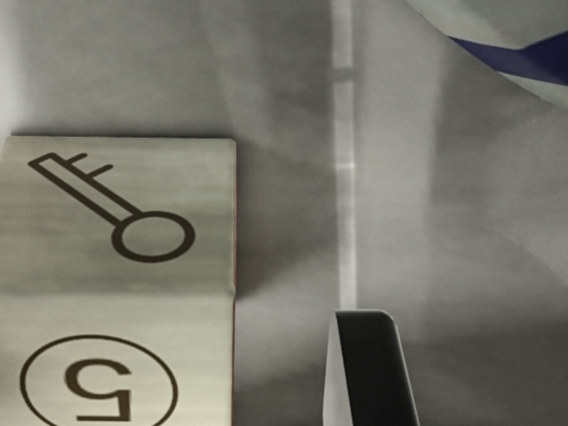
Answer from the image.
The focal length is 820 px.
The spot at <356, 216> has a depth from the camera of 11.7 centimeters.
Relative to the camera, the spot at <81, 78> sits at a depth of 10.2 centimeters.
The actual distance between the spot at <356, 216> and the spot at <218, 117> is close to 2.5 centimeters.
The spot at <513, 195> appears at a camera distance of 11.6 centimeters.
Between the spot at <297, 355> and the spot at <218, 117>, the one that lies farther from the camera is the spot at <297, 355>.
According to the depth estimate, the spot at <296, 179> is 11.3 centimeters from the camera.
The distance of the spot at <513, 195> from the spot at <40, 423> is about 7.0 centimeters.
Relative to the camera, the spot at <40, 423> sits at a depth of 9.5 centimeters.
